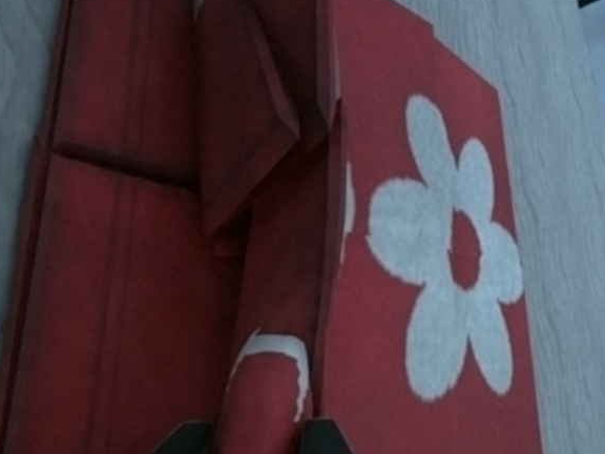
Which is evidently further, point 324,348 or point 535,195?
point 535,195

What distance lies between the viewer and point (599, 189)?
0.393 meters

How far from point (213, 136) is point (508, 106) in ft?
0.746

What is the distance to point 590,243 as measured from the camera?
36.2cm

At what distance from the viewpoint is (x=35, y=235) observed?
0.130 metres

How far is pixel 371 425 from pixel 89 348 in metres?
0.079

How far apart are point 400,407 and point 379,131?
8.3 centimetres

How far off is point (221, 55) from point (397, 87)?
7.8 centimetres

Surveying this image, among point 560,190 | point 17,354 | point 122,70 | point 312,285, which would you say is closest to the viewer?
point 312,285

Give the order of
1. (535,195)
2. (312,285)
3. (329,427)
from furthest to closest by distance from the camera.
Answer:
(535,195) > (312,285) > (329,427)

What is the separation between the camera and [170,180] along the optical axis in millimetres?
156

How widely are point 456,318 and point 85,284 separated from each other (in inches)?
4.90

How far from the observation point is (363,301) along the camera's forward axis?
0.171 m

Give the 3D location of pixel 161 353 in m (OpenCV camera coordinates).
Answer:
(-0.032, 0.028, 0.141)

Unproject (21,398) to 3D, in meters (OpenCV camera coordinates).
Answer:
(-0.053, 0.032, 0.119)

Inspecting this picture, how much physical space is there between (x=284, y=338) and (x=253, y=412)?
17 millimetres

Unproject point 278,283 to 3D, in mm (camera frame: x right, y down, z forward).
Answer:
(-4, 10, 113)

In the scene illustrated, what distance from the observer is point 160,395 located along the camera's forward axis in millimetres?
139

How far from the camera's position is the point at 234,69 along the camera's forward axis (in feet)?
0.431

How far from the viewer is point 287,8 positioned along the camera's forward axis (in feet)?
0.383

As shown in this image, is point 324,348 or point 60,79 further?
point 60,79

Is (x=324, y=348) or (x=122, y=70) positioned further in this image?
(x=122, y=70)

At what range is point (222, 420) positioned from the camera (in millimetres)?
78
